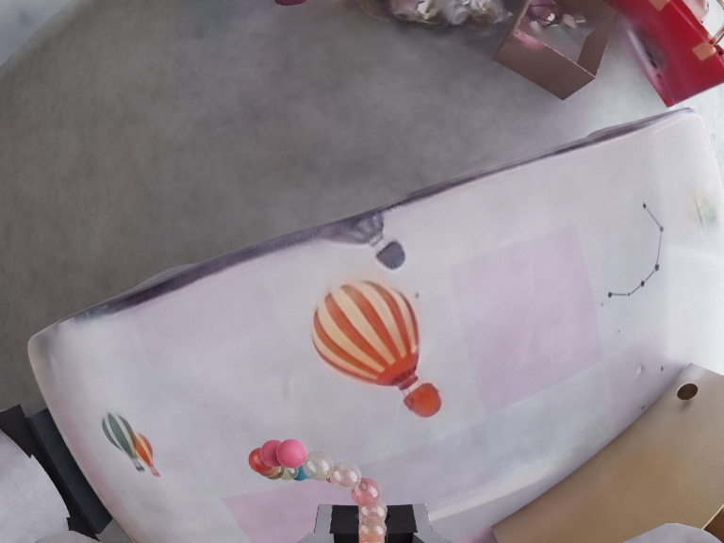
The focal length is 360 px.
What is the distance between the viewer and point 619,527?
0.485ft

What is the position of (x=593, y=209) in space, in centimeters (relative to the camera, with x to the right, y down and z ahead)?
(15.8, -4.2, 20.6)

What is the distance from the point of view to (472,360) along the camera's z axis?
8.41 inches

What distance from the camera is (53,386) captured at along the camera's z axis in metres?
0.205

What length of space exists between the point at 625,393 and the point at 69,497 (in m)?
0.520

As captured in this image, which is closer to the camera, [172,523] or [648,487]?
[648,487]

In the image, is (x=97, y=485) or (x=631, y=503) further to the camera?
(x=97, y=485)

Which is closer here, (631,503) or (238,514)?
(631,503)

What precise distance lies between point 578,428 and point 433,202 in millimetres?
202

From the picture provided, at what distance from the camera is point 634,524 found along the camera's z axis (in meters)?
0.141

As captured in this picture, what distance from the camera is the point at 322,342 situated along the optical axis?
0.695ft

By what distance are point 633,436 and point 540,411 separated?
99mm

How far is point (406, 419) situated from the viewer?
8.50 inches

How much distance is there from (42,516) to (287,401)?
0.949 ft

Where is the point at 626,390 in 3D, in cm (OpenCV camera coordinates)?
(20.9, 9.4, 21.6)

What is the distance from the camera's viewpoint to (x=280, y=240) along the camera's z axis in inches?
8.30

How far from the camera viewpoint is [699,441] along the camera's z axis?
152 mm
